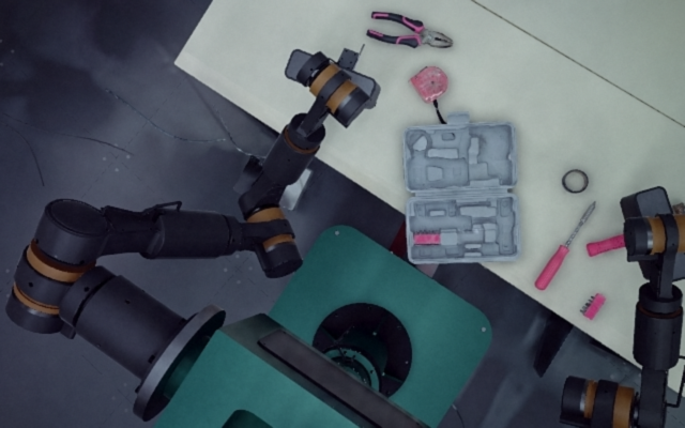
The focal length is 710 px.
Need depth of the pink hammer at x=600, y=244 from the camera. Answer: About 1.23 metres.
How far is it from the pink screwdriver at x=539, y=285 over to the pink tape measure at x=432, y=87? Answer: About 0.40 metres.
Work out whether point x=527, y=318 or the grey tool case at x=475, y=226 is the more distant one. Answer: Point x=527, y=318.
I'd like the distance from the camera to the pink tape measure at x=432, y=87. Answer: About 1.28 metres.
